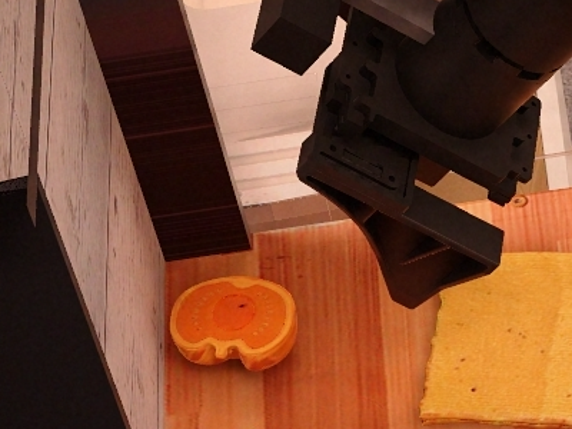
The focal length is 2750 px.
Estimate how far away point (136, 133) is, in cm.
134.9
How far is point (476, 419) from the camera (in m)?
1.31
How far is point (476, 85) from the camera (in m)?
1.17
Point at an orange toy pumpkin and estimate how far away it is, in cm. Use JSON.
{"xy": [243, 316], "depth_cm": 135.5}
